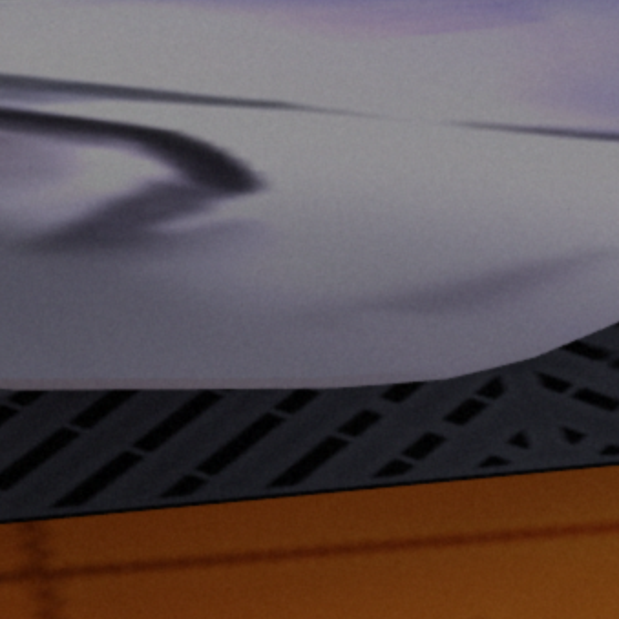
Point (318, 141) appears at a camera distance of 101.7 cm.
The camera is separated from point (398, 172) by 100.9 cm.
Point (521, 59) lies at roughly 106.3 cm from the camera.
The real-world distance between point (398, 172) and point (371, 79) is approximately 4.3 cm.
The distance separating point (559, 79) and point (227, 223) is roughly 10.1 cm.
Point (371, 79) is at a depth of 104.6 cm.
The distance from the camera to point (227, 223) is 98.8 cm.
